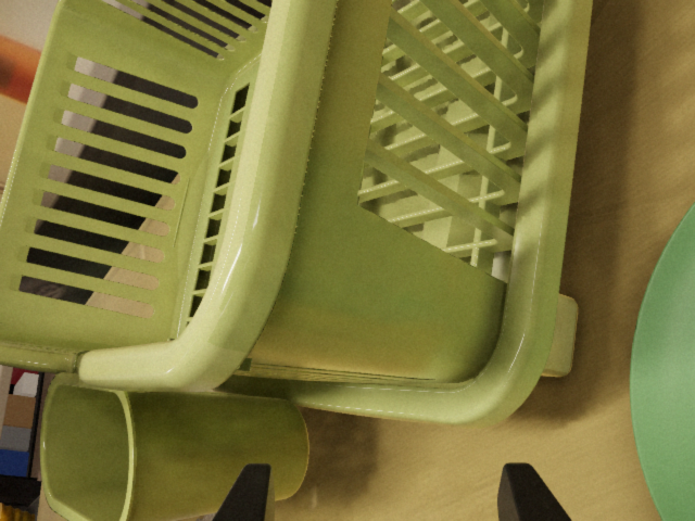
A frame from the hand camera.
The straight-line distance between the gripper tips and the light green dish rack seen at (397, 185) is 27.7 centimetres.
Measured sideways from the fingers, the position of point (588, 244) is 10.0 centimetres right.
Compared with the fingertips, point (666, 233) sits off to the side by 12.2 centimetres right.
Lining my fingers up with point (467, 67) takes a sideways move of 5.3 centimetres right.
